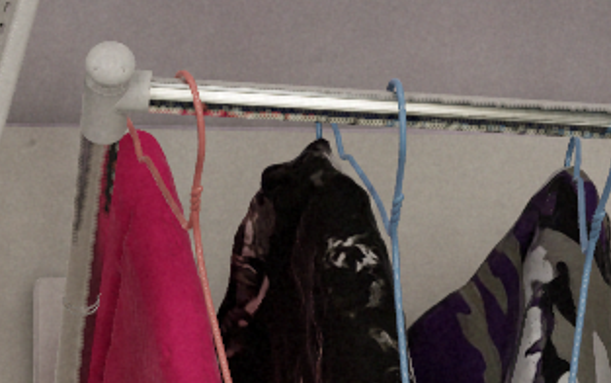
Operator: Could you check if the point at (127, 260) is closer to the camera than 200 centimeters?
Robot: yep
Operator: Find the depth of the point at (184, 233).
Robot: 147 centimeters
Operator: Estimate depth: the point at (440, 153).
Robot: 185 centimeters
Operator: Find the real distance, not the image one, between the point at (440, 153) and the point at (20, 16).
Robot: 67 centimeters
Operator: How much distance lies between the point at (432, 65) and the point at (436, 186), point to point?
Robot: 10 centimeters
